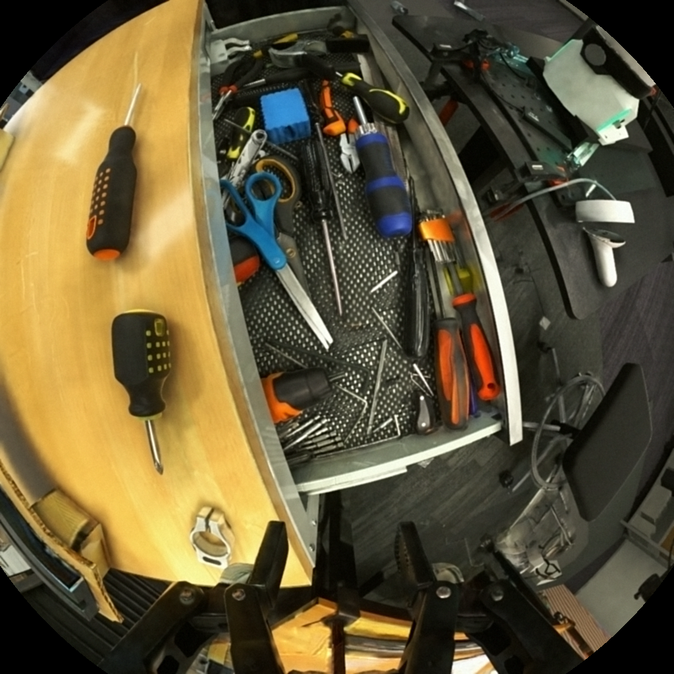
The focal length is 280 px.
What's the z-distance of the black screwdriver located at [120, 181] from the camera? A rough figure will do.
12 cm.
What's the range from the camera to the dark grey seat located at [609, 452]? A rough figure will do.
54 cm.
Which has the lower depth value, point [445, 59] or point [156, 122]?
Point [156, 122].
